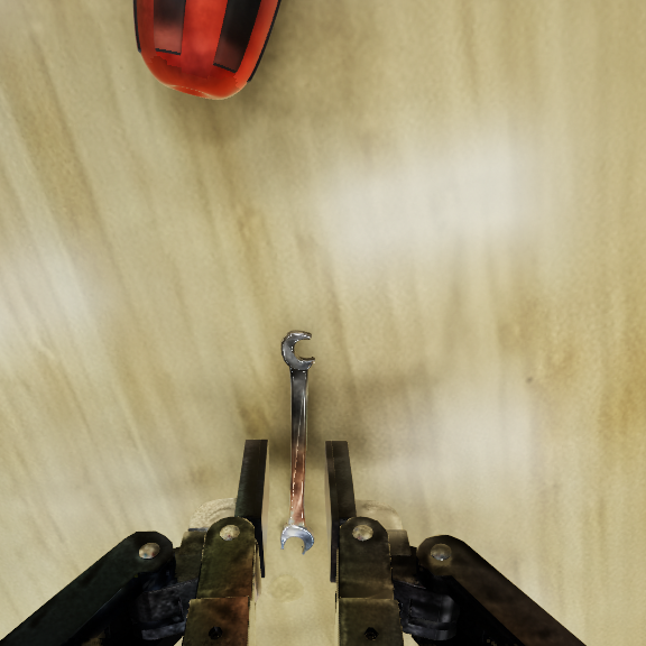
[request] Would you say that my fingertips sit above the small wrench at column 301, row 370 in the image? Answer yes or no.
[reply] No.
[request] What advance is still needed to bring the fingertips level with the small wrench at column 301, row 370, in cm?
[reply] About 0.5 cm, forward only.
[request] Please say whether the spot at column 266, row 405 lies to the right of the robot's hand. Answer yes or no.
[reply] no
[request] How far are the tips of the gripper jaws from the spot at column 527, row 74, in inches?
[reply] I'd put it at 5.2 in.
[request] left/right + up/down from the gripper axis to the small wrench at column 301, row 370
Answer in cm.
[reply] It's 0.1 cm right and 3.3 cm up.
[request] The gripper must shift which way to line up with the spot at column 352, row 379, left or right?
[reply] Right, no doubt.
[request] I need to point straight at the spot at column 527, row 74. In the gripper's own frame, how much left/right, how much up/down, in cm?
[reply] Move 6.0 cm right and 11.7 cm up.
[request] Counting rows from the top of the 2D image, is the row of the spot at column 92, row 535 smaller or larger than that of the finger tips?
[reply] The row number is larger for the spot at column 92, row 535.
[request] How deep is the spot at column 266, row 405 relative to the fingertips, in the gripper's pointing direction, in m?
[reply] 0.009 m.
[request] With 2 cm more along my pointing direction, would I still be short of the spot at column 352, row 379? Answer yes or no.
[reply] no
